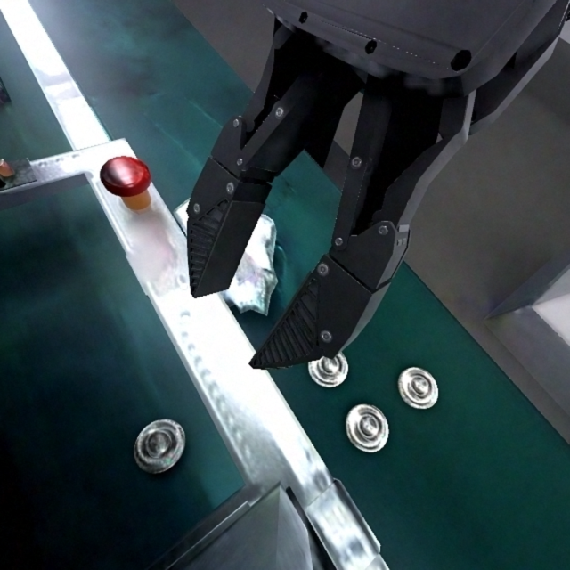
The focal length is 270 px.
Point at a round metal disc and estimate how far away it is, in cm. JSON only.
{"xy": [156, 456], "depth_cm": 19.7}
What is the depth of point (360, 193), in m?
0.091
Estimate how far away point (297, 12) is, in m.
0.077
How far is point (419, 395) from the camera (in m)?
0.237
